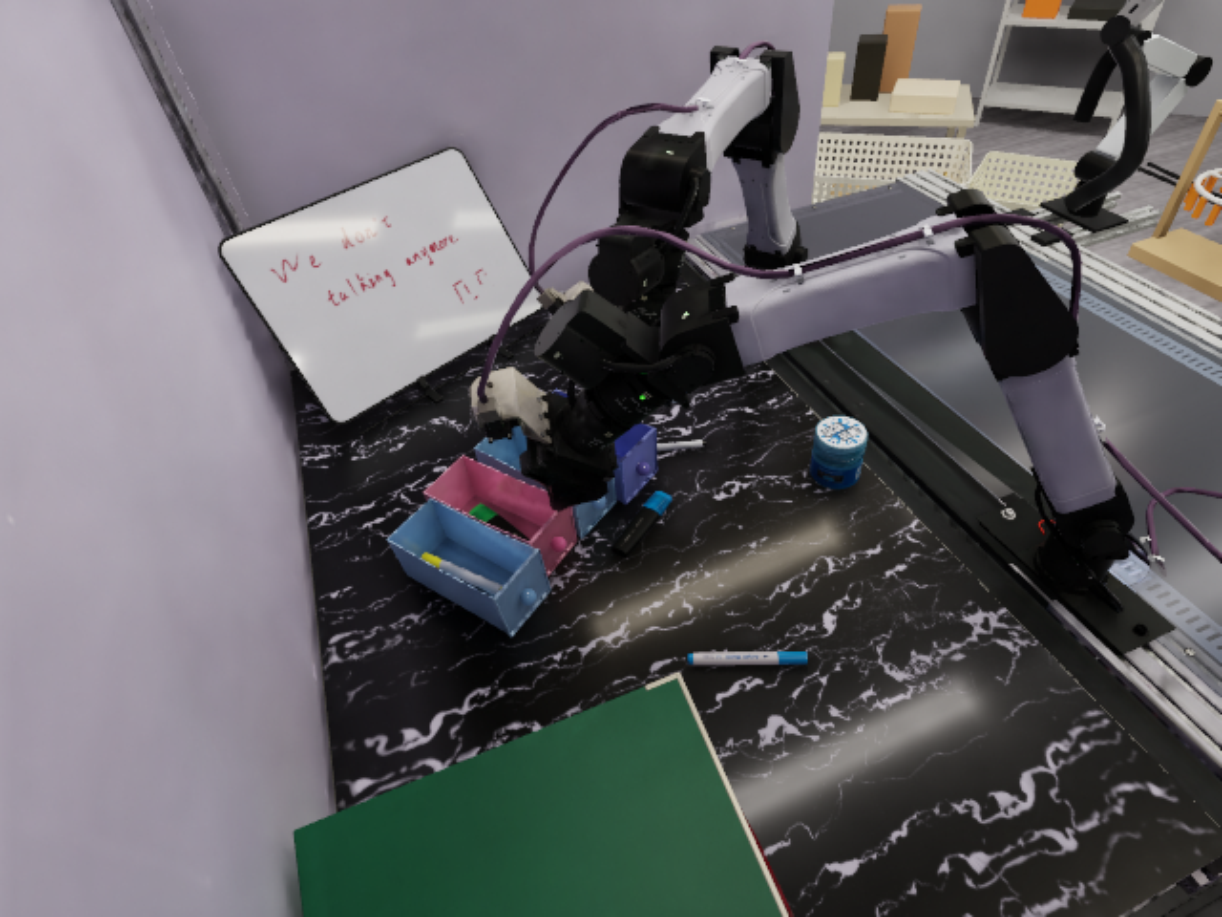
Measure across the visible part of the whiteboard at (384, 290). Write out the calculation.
Actual size ≈ 41.7 cm
Edges: (280, 349), (503, 224)
Size in the image = √((503 - 280)² + (349 - 224)²) = 256 px
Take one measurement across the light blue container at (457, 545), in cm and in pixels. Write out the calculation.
Actual size ≈ 18.6 cm
Edges: (405, 521), (540, 602)
Size in the image = √((540 - 405)² + (602 - 521)²) = 157 px
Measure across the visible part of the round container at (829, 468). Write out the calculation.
Actual size ≈ 6.2 cm
Edges: (809, 466), (861, 472)
Size in the image = √((861 - 809)² + (472 - 466)²) = 52 px
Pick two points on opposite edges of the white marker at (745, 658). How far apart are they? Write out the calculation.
Actual size ≈ 9.3 cm
Edges: (687, 658), (779, 658)
Size in the image = 779 - 687 = 92 px
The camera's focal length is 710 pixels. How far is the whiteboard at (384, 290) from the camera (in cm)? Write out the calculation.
Depth = focal length × actual size / size in the image = 710 × 41.7 / 256 = 115.7 cm
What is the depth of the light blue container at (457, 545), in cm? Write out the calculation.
Depth = focal length × actual size / size in the image = 710 × 18.6 / 157 = 84.1 cm
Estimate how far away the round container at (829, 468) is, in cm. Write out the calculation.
Depth = focal length × actual size / size in the image = 710 × 6.2 / 52 = 84.7 cm
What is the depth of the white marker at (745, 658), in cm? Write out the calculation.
Depth = focal length × actual size / size in the image = 710 × 9.3 / 92 = 71.8 cm
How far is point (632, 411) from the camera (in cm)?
62.9
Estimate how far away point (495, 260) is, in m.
1.188
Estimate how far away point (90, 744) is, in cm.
34.8
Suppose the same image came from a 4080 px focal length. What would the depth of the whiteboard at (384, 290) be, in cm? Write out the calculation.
Depth = focal length × actual size / size in the image = 4080 × 41.7 / 256 = 664.6 cm
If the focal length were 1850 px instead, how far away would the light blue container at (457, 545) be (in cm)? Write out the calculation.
Depth = focal length × actual size / size in the image = 1850 × 18.6 / 157 = 219.2 cm
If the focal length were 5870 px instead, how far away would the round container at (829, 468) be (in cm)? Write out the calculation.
Depth = focal length × actual size / size in the image = 5870 × 6.2 / 52 = 699.9 cm
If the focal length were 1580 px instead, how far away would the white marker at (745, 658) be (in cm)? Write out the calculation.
Depth = focal length × actual size / size in the image = 1580 × 9.3 / 92 = 159.7 cm
